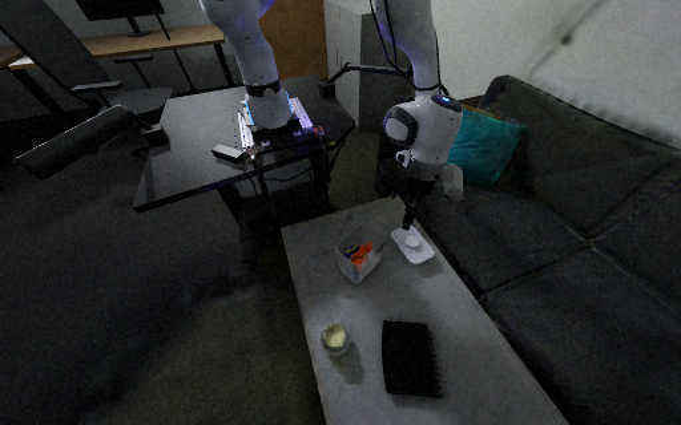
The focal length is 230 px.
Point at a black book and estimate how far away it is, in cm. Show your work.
Location: (405, 349)
Edge pixels: (382, 359), (433, 359)
Apparent size = 433 - 382 = 51 px
Physical size: about 14.1 cm
Distance = focal length * physical size / apparent size = 230 * 14.1 / 51 = 63.6 cm
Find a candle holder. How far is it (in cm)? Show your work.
Location: (335, 340)
Edge pixels: (321, 339), (349, 339)
Apparent size = 349 - 321 = 28 px
Physical size: about 7.8 cm
Distance = focal length * physical size / apparent size = 230 * 7.8 / 28 = 64.1 cm
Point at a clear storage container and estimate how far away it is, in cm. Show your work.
Location: (365, 233)
Edge pixels: (340, 270), (381, 229)
Apparent size = sqrt((381 - 340)^2 + (270 - 229)^2) = 58 px
Physical size: about 19.8 cm
Distance = focal length * physical size / apparent size = 230 * 19.8 / 58 = 78.5 cm
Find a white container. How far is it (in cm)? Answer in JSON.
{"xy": [411, 241], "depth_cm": 85.6}
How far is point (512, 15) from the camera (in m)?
1.198
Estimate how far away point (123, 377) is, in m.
1.021
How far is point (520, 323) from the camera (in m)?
0.767
